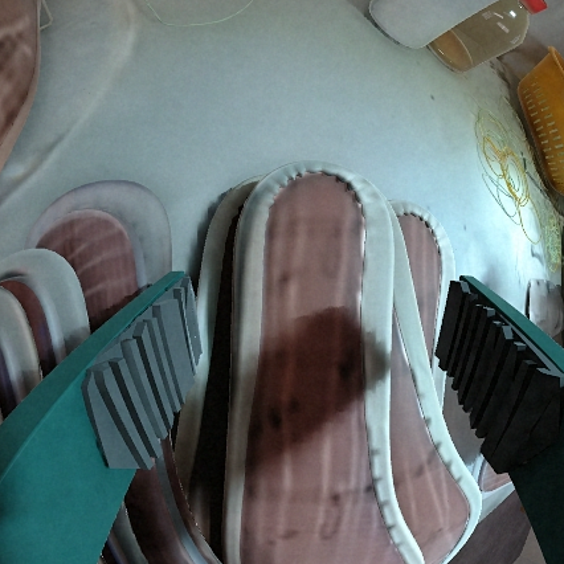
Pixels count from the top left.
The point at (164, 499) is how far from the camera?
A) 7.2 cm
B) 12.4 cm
A
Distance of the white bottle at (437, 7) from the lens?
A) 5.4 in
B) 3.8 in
A
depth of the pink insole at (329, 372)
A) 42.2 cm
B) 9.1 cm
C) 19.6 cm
B
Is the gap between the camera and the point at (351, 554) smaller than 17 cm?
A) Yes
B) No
A
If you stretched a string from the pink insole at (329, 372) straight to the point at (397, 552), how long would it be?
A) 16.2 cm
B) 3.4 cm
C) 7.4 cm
C
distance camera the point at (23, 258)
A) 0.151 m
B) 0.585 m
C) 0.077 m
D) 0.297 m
C
